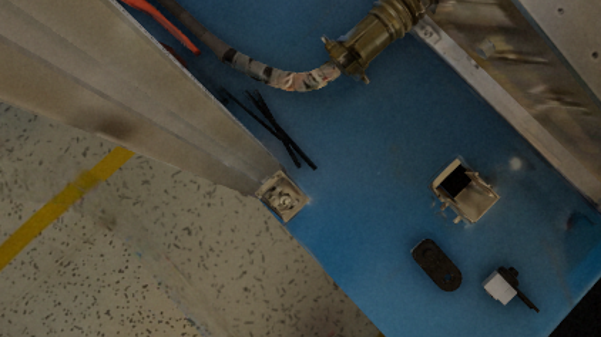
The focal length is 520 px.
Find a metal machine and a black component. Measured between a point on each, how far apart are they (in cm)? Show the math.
Metal machine: pixel (558, 105), depth ≈ 44.2 cm
Black component: pixel (435, 265), depth ≈ 47.2 cm
Difference in the image plane ≈ 17.6 cm
Depth difference = 47.2 − 44.2 = 3.0 cm
Total distance = √(difference in the image plane² + depth difference²) = √(17.6² + 3.0²) = 17.9 cm
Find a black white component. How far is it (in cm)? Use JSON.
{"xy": [504, 280], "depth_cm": 47.5}
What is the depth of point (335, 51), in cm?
45.7
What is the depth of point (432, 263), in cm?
47.0
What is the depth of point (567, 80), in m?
0.402
